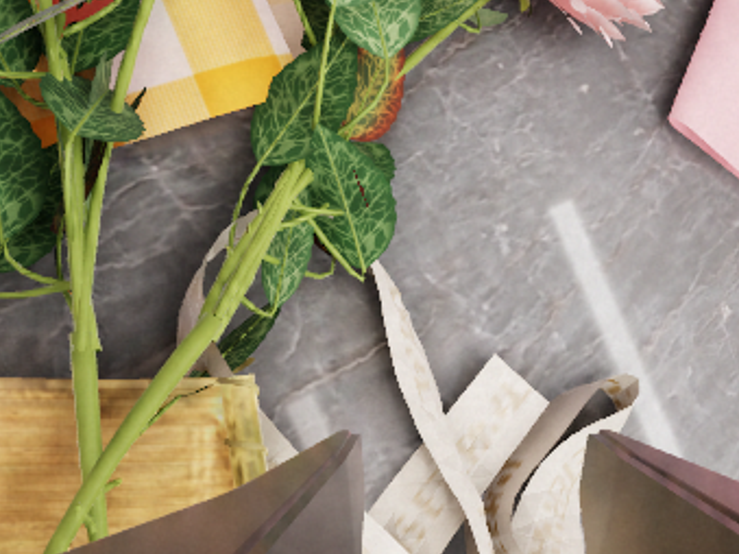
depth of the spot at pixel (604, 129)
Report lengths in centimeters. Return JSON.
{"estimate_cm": 34.9}
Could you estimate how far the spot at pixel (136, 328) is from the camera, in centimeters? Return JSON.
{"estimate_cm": 27.8}
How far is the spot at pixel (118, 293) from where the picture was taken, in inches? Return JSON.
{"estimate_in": 10.9}
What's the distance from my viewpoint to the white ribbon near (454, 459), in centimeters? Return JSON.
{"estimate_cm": 28.5}
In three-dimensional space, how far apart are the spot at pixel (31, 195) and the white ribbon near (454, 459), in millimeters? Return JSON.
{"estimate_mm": 138}
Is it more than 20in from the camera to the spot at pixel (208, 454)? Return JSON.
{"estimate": false}
